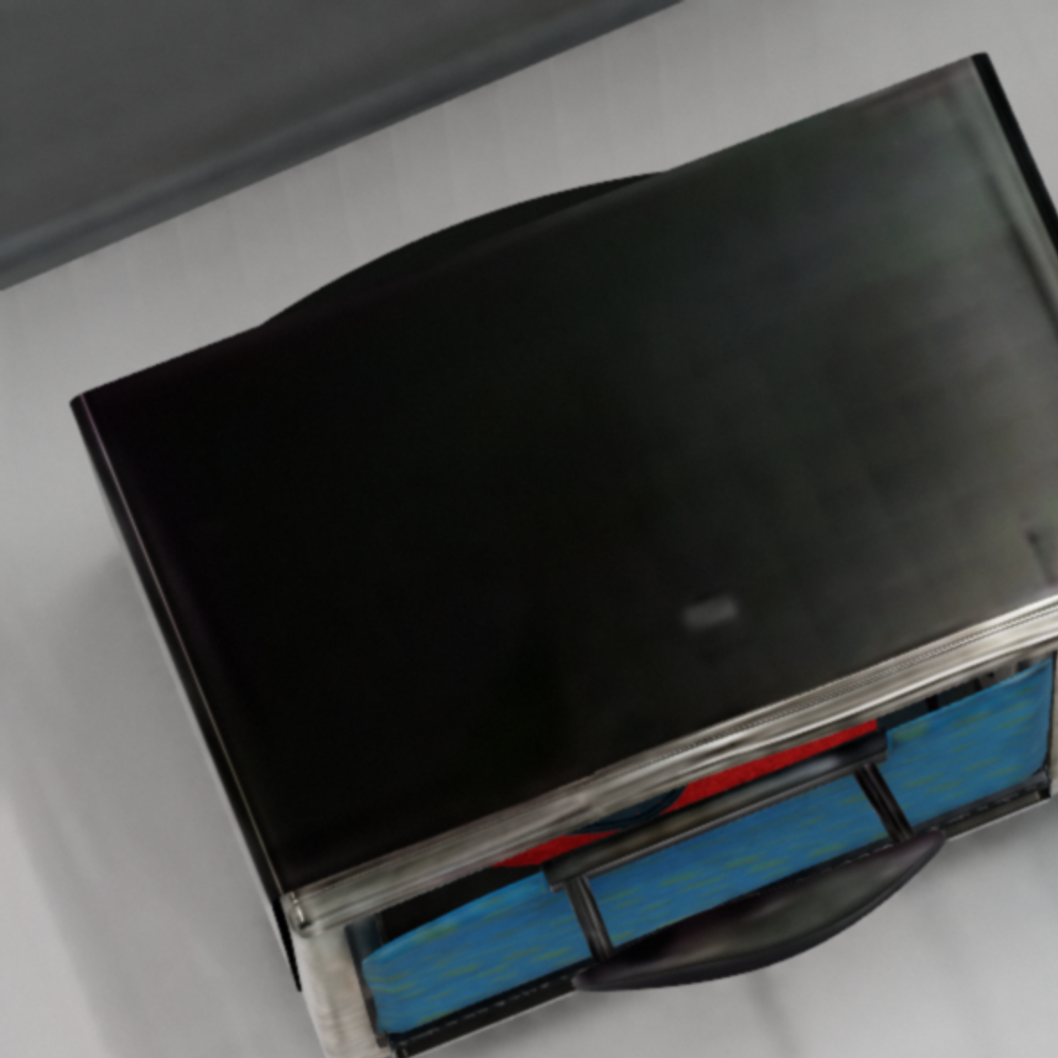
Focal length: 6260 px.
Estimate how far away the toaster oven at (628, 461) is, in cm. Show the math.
Actual size ≈ 30.3 cm
Endpoints: (524, 201), (821, 942)
Size in the image = √((821 − 524)² + (942 − 201)²) = 798 px
Distance = focal length × actual size / size in the image = 6260 × 30.3 / 798 = 237.7 cm
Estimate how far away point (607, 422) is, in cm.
233.4
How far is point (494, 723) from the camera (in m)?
2.308
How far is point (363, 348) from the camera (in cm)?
233.6
